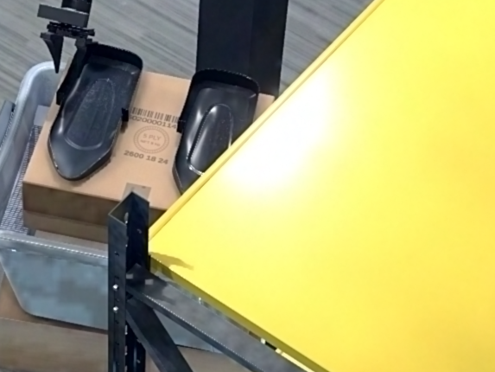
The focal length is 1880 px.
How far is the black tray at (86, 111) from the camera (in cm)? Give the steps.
Physical size ≈ 13.7 cm
Edges: (56, 102), (121, 122)
Apparent size = √((121 - 56)² + (122 - 102)²) = 68 px
Distance from the camera = focal length · physical size / apparent size = 1880 · 13.7 / 68 = 378.8 cm
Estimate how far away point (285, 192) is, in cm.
245.7
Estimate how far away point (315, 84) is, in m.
2.589
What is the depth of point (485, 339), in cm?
232.9
